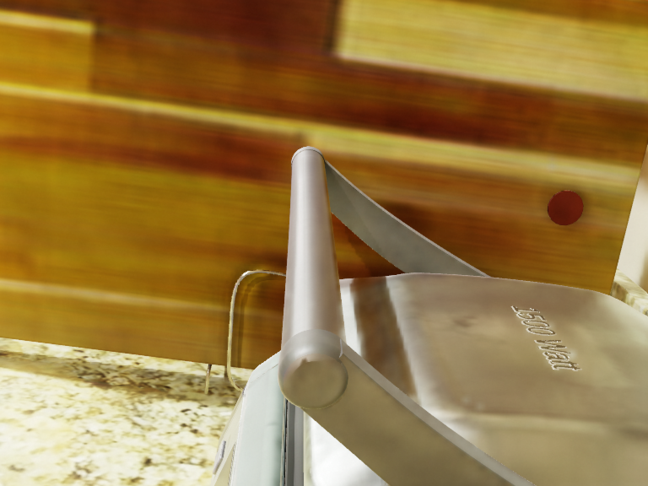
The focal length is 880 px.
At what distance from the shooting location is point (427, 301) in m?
0.46

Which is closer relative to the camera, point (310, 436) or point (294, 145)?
point (310, 436)

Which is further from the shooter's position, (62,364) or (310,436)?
(62,364)

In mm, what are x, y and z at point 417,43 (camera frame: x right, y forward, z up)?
(64, 600, 136)

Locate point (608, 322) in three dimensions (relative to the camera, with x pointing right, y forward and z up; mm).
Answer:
(147, 455, -41)

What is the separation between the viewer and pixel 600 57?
0.61 m

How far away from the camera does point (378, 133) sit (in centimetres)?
61.7

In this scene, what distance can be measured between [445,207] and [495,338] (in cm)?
22.8

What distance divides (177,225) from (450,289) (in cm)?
23.2

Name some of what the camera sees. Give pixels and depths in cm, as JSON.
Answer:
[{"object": "bent metal bar", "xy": [235, 386], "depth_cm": 65.3}]

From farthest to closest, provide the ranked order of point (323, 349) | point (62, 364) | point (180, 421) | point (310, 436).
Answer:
1. point (62, 364)
2. point (180, 421)
3. point (310, 436)
4. point (323, 349)

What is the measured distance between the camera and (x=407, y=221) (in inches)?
24.97

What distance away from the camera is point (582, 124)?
61.8cm

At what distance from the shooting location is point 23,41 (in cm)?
59.4

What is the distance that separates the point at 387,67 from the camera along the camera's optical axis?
604mm

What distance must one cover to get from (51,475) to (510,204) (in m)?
0.36

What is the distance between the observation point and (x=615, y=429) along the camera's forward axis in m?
0.33

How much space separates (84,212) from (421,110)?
0.25 m
